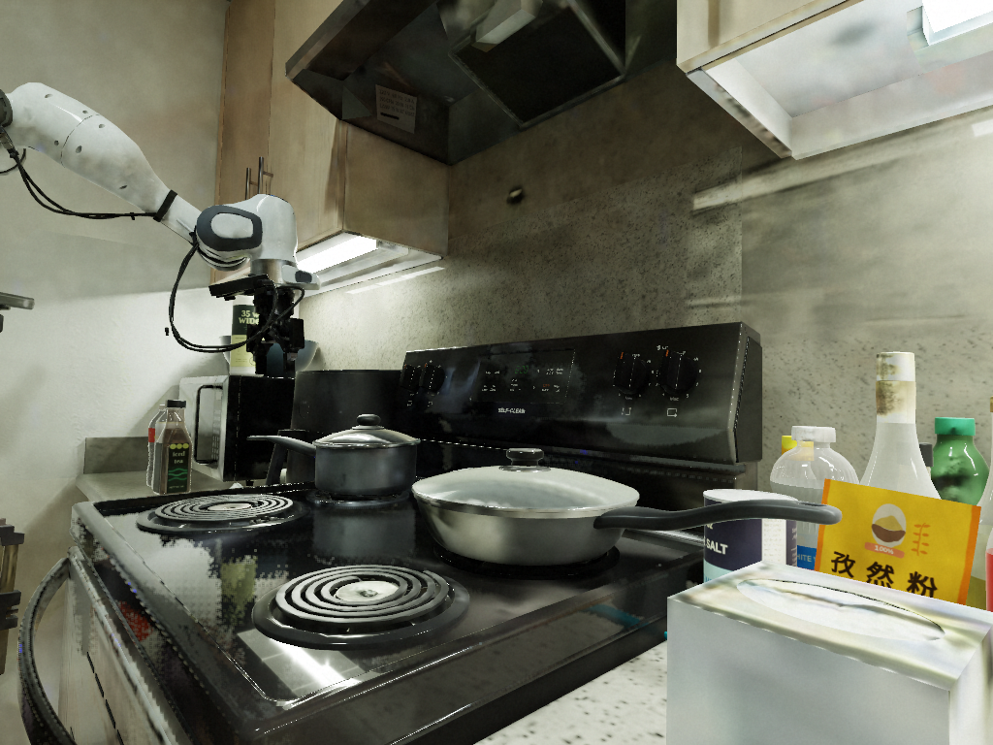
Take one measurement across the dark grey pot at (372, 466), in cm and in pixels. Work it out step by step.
True size ≈ 7.7 cm
Opposite edges: (328, 492), (331, 447)
Size in pixels = √((331 − 328)² + (492 − 447)²) = 45 px
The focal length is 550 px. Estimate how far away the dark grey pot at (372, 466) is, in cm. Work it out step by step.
Distance = focal length × true size ÷ size in pixels = 550 × 7.7 ÷ 45 = 94.1 cm
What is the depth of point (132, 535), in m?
0.690
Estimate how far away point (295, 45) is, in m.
1.350
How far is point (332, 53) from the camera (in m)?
1.008
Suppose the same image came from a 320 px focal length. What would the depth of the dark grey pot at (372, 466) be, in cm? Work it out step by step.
Distance = focal length × true size ÷ size in pixels = 320 × 7.7 ÷ 45 = 54.8 cm
